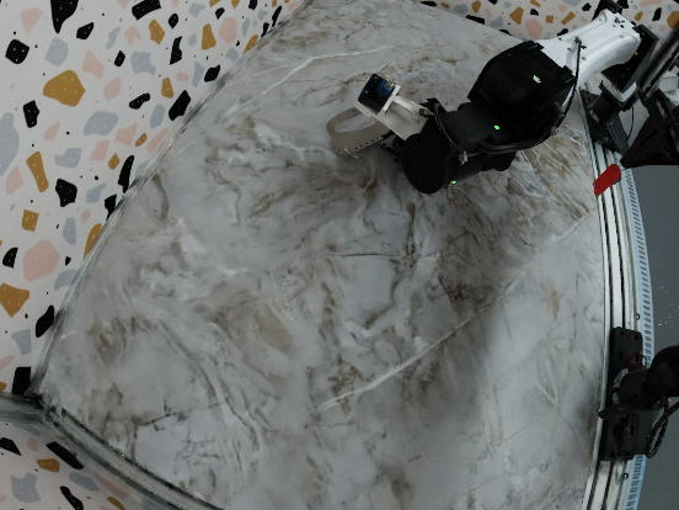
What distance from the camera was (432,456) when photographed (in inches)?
12.53

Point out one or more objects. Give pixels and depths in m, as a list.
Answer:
- grey key holder [364, 137]: 0.486 m

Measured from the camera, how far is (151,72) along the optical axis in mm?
398

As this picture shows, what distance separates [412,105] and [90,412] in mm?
537

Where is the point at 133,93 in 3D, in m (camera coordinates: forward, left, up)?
(0.384, 0.300, 0.214)

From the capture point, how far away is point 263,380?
346mm

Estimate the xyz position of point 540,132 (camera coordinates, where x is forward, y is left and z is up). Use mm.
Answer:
(250, -178, 107)

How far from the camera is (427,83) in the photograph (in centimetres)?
56.1

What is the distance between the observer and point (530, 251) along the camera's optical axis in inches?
16.82

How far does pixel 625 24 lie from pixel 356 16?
1.955 ft

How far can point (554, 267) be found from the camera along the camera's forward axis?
418 mm

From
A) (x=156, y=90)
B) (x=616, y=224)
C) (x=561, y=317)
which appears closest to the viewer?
(x=561, y=317)

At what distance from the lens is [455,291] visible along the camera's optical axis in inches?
15.70

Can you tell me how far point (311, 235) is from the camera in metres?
0.418

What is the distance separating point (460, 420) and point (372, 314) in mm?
160

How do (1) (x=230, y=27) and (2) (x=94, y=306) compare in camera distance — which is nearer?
(2) (x=94, y=306)

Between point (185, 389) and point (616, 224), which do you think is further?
point (616, 224)

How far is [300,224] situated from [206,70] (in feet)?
1.189
